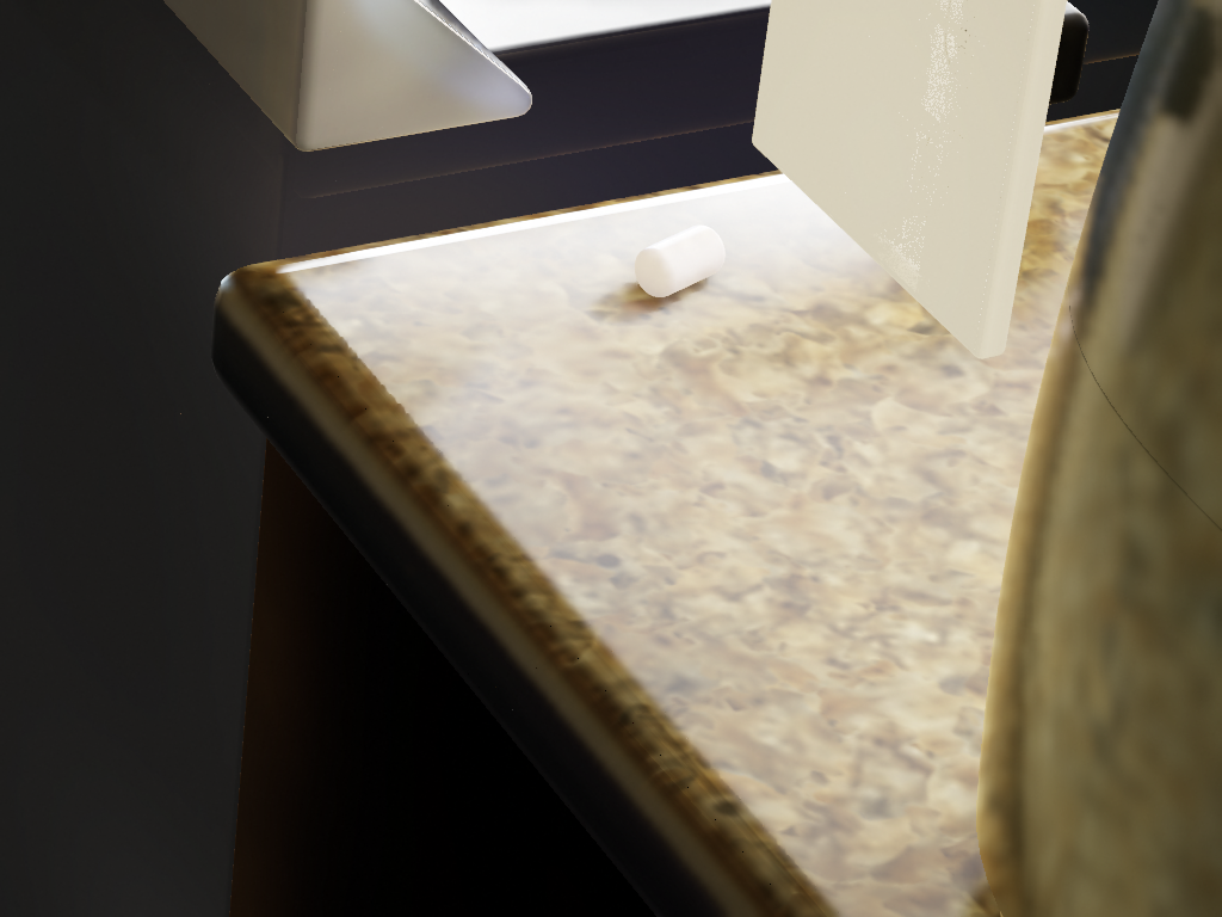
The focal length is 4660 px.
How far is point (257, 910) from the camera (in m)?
1.482
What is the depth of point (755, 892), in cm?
114.7
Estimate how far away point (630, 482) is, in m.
1.293
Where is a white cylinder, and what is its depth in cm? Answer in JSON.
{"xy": [686, 256], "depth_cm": 137.4}
